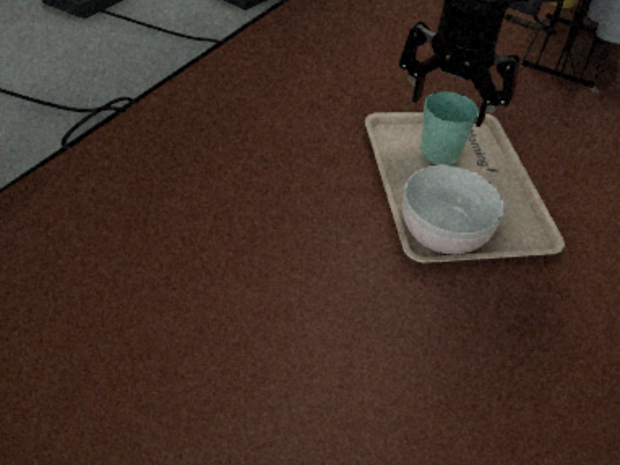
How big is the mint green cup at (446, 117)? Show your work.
Real span: about 10.0 cm
Edge pixels: (429, 160), (457, 93)
Span in the image = sqrt((457 - 429)^2 + (160 - 93)^2) = 73 px
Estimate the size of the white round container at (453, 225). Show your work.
Real span: about 12.3 cm
Edge pixels: (402, 209), (502, 209)
Span in the image = 502 - 402 = 100 px
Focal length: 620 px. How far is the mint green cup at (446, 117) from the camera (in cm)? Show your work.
Depth = focal length * real span / span in the image = 620 * 10.0 / 73 = 84.9 cm
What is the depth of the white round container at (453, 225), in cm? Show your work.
Depth = focal length * real span / span in the image = 620 * 12.3 / 100 = 76.3 cm
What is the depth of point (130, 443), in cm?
53.6
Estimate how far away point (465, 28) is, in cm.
71.5
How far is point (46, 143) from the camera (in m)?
0.80
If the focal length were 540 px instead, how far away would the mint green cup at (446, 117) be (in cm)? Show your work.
Depth = focal length * real span / span in the image = 540 * 10.0 / 73 = 74.0 cm
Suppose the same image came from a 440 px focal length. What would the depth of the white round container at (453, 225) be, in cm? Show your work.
Depth = focal length * real span / span in the image = 440 * 12.3 / 100 = 54.1 cm
